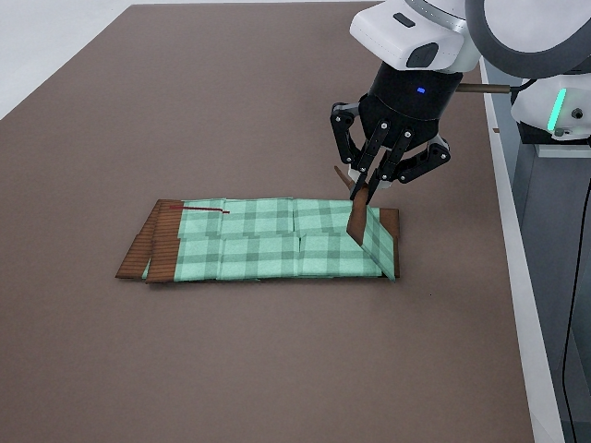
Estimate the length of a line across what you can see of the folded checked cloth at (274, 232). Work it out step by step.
Actual size ≈ 31.6 cm
Opposite edges: (139, 233), (399, 232)
Size in the image = √((399 − 139)² + (233 − 232)²) = 260 px
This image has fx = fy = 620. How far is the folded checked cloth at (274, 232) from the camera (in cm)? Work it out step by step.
Distance = focal length × actual size ÷ size in the image = 620 × 31.6 ÷ 260 = 75.4 cm
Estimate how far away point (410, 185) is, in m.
0.821
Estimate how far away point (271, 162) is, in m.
0.888
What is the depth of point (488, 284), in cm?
66.4
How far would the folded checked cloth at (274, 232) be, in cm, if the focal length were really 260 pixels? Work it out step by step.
Distance = focal length × actual size ÷ size in the image = 260 × 31.6 ÷ 260 = 31.6 cm
